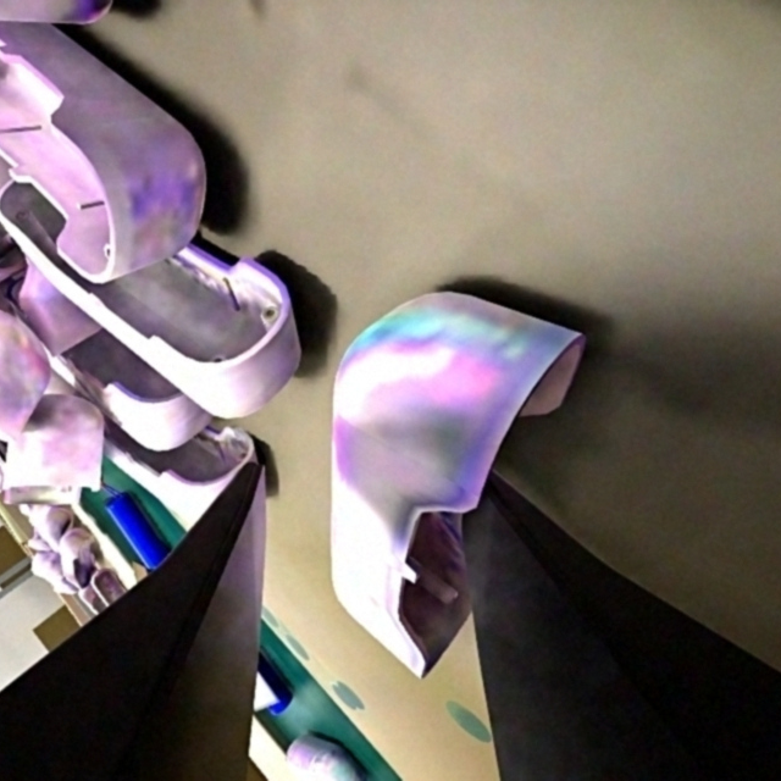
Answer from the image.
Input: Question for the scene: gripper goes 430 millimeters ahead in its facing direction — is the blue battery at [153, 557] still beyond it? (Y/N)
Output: N
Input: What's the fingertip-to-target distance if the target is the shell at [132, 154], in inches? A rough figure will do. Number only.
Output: 3
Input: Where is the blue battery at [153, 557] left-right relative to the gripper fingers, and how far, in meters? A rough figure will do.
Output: 0.14 to the left
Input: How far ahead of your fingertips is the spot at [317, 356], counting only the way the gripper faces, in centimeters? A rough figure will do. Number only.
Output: 5
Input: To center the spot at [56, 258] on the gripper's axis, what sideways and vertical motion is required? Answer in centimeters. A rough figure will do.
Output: 8 to the left and 3 up
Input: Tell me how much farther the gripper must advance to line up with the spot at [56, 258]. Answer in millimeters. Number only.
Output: 80
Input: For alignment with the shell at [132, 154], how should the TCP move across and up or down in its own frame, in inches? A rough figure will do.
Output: 2 to the left and 2 up
